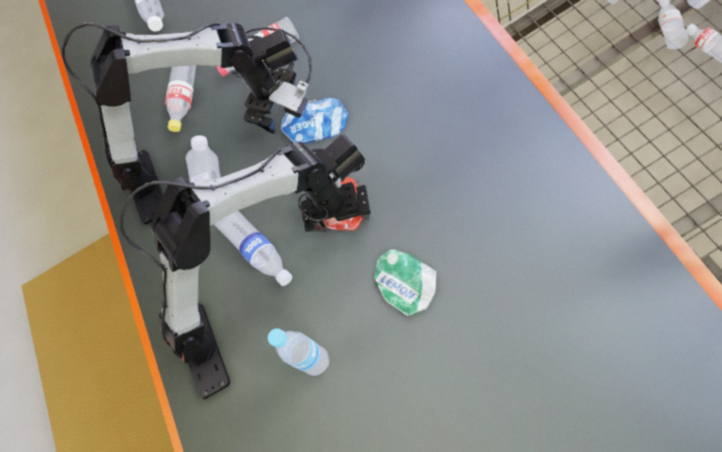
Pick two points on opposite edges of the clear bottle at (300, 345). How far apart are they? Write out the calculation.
Real span ~ 5.9 cm
Edges: (289, 364), (307, 336)
Apparent span = sqrt((307 - 289)**2 + (364 - 336)**2) = 33 px
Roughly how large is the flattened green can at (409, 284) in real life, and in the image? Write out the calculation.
Real span ~ 13.8 cm
Edges: (377, 263), (431, 300)
Apparent span = sqrt((431 - 377)**2 + (300 - 263)**2) = 65 px
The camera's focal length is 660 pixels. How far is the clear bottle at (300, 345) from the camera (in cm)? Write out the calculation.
Depth = focal length * real span / apparent span = 660 * 5.9 / 33 = 118.0 cm
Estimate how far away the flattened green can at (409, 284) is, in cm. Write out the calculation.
Depth = focal length * real span / apparent span = 660 * 13.8 / 65 = 140.1 cm
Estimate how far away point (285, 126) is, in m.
1.545
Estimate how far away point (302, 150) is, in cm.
116.9
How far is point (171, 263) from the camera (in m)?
1.086
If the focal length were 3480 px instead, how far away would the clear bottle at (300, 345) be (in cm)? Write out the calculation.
Depth = focal length * real span / apparent span = 3480 * 5.9 / 33 = 622.2 cm
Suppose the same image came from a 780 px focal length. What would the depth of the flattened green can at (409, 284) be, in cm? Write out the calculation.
Depth = focal length * real span / apparent span = 780 * 13.8 / 65 = 165.6 cm
